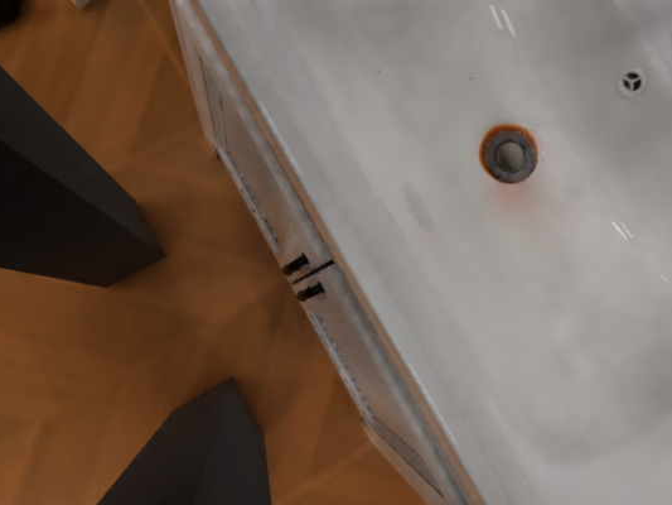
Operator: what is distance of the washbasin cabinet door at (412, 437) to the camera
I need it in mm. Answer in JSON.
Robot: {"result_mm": 560}
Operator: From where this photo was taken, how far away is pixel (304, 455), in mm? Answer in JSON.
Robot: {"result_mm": 1144}
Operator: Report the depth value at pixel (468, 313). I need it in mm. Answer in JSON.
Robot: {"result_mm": 499}
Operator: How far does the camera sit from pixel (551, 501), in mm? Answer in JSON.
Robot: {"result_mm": 438}
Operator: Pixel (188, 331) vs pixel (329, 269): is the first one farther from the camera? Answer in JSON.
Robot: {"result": true}
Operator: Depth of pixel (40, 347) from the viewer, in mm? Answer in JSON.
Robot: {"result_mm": 1085}
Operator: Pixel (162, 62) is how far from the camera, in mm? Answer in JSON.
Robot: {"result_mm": 1194}
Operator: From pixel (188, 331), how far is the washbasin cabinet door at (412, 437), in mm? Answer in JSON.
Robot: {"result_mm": 700}
